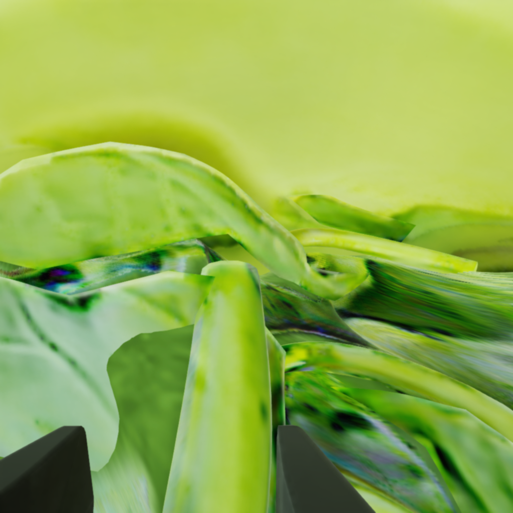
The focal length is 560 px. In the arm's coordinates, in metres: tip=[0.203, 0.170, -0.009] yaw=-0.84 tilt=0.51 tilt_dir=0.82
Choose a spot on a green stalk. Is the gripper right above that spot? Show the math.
Green stalk: pixel (201, 473)
Spot straight below the gripper: (196, 450)
Offset right in the picture ≈ 0.001 m
Offset up in the picture ≈ -0.003 m
Picture right, in the arm's axes = (cos(yaw), sin(yaw)) = (cos(-0.84), sin(-0.84)) = (0.667, -0.745)
Picture up, in the arm's axes = (-sin(yaw), cos(yaw)) = (0.745, 0.667)
Move = offset right * picture right + offset up * picture up = 0.001 * (0.667, -0.745) + (-0.003) * (0.745, 0.667) = (-0.002, -0.003) m
Goal = tip + move = (0.203, 0.170) + (-0.002, -0.003) = (0.201, 0.167) m
Distance to move = sqrt((-0.002)^2 + (-0.003)^2) = 0.004 m
Lined up (within 0.02 m)? 0.004 < 0.02, so yes
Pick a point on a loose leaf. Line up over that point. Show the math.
Loose leaf: pixel (142, 211)
Spot straight below the gripper: (196, 450)
Offset right in the picture ≈ -0.018 m
Offset up in the picture ≈ 0.046 m
Picture right, in the arm's axes = (cos(yaw), sin(yaw)) = (cos(-0.84), sin(-0.84)) = (0.667, -0.745)
Picture up, in the arm's axes = (-sin(yaw), cos(yaw)) = (0.745, 0.667)
Move = offset right * picture right + offset up * picture up = -0.018 * (0.667, -0.745) + 0.046 * (0.745, 0.667) = (0.022, 0.044) m
Goal = tip + move = (0.203, 0.170) + (0.022, 0.044) = (0.225, 0.214) m
Distance to move = sqrt(0.022^2 + 0.044^2) = 0.049 m
Lined up already (within 0.02 m)? 0.049 >= 0.02, so no
